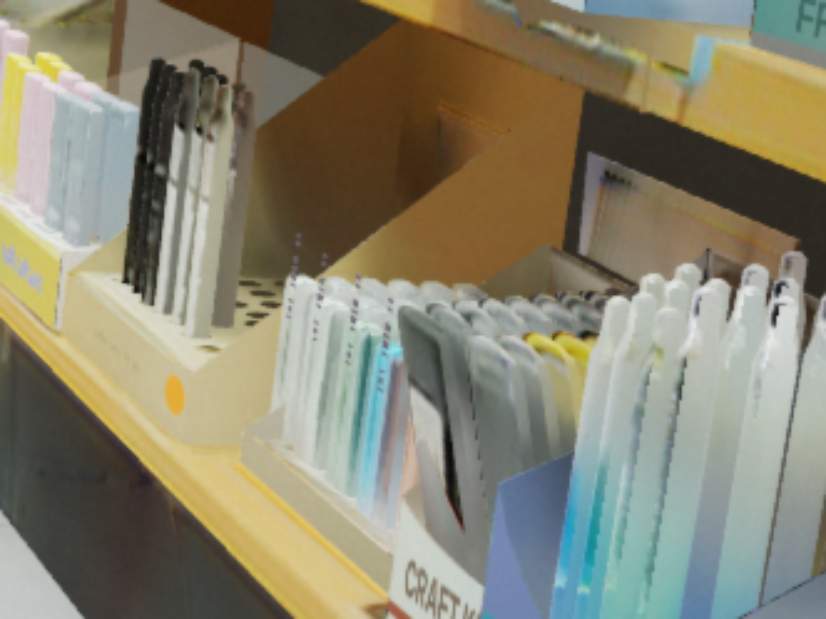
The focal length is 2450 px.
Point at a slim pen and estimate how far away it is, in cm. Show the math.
Position in the image: (207, 222)
Edges: (196, 337), (225, 84)
Size in pixels = √((225 - 196)² + (337 - 84)²) = 255 px
Physical size ≈ 9.8 cm
Distance = focal length · physical size / size in pixels = 2450 · 9.8 / 255 = 94.2 cm
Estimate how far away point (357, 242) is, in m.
1.066
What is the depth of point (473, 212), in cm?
91.5
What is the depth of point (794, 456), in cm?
61.1
